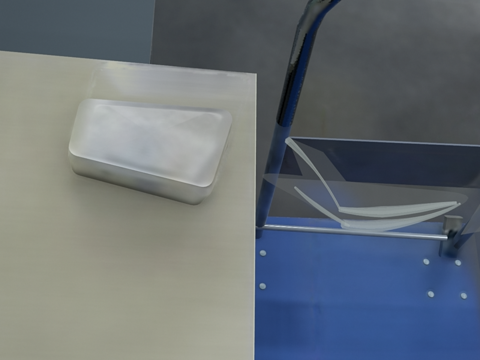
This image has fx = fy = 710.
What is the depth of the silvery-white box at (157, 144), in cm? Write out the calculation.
True span ≈ 19.9 cm
Endpoints: (74, 123), (221, 160)
Apparent span = √((221 − 74)² + (160 − 123)²) = 152 px
Distance from the camera = focal length × true span / apparent span = 710 × 19.9 / 152 = 93.0 cm
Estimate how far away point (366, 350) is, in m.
1.463
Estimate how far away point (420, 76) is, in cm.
204.1
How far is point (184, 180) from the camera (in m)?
0.910
